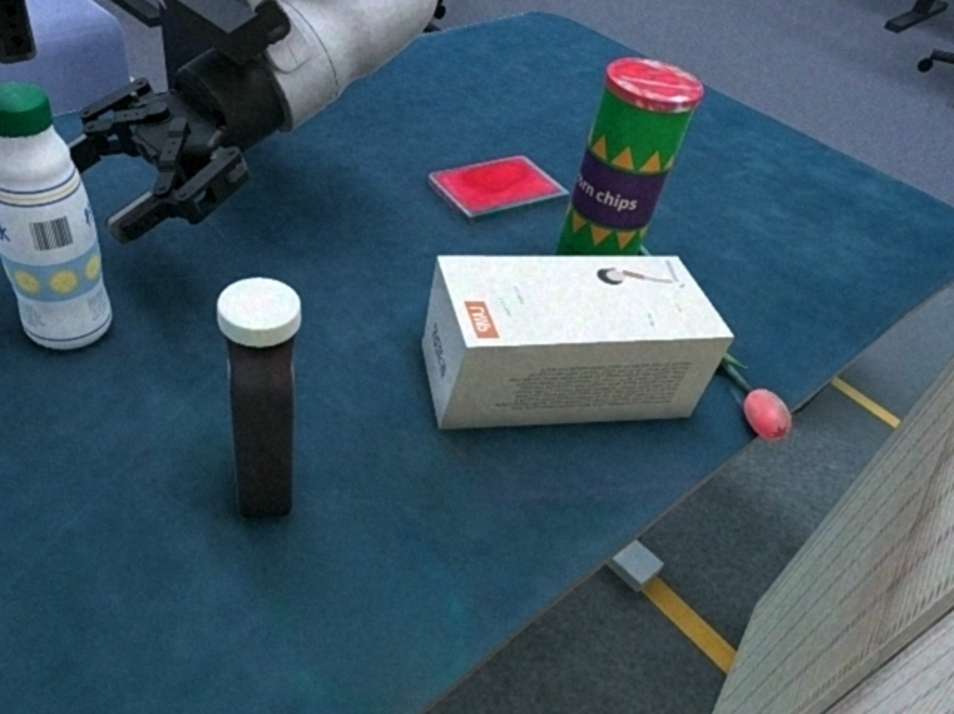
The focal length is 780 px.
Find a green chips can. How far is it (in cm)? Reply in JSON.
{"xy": [611, 215], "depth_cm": 64.6}
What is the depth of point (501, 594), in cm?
50.3
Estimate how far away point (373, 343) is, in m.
0.653
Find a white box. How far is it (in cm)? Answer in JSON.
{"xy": [501, 374], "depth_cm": 55.8}
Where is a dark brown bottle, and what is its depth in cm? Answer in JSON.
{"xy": [254, 367], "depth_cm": 42.7}
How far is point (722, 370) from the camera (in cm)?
68.4
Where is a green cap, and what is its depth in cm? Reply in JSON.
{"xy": [33, 113], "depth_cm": 48.3}
